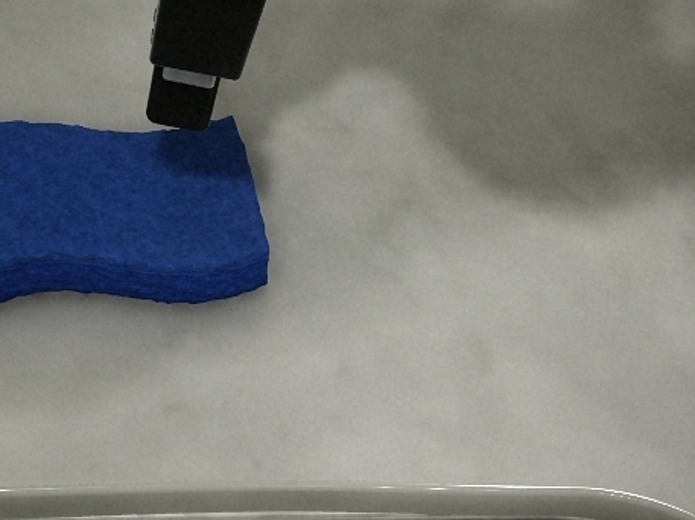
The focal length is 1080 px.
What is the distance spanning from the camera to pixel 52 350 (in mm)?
370

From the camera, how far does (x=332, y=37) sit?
19.90 inches

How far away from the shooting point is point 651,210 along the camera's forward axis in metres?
0.47

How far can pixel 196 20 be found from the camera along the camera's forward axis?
29.4cm

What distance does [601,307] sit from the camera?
433 mm

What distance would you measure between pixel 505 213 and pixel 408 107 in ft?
0.23

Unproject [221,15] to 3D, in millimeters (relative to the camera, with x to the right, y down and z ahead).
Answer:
(-34, -65, 291)

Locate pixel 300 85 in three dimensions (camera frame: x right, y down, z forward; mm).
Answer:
(-21, -77, 480)

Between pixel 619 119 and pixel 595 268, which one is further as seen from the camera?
pixel 619 119

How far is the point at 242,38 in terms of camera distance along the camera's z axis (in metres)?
0.30

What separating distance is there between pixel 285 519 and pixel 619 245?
18.6cm

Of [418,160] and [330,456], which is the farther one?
[418,160]

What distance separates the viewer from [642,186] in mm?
483

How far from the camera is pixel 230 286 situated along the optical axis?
0.39m

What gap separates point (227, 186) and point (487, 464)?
0.14 metres

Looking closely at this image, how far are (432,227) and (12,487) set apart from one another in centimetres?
19.6

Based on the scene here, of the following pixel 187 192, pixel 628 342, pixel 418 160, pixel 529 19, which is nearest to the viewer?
pixel 187 192
